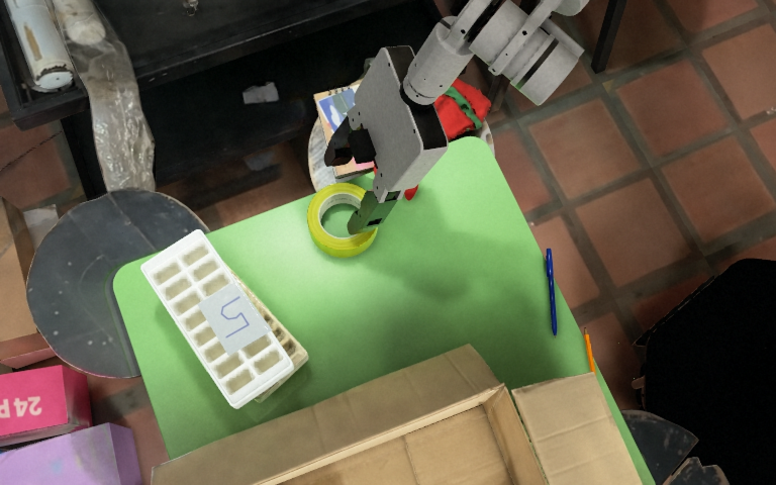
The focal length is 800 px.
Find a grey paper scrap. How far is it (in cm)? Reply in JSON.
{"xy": [254, 95], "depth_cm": 189.9}
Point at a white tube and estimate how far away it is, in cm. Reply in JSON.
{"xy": [31, 16], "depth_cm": 138.9}
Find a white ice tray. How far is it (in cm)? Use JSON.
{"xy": [181, 289], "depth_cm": 115.7}
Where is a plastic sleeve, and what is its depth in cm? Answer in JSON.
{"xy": [126, 133], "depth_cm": 136.6}
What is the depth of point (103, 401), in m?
1.873
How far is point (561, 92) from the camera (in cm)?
216.0
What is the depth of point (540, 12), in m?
0.837
